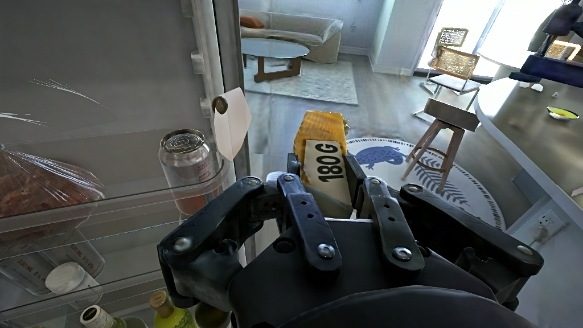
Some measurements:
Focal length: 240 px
Operator: What is the direct line distance between the stool at [454, 120] and pixel [176, 109]? Report lengths in mm.
Robot: about 1819 millimeters
Operator: Would you say the stool at [454, 120] or pixel [176, 109] is farther from the camera?
Robot: the stool at [454, 120]
Operator: I'd like the distance from the camera to pixel [327, 239]. Report lengths in mm.
Robot: about 83 millimeters
Operator: Quick one: how much further out is pixel [229, 230] than pixel [324, 297]? Report lengths in mm.
Robot: about 33 millimeters
Operator: What's the camera depth reading for pixel [94, 33]? Report lengths in mm.
Robot: about 279 millimeters
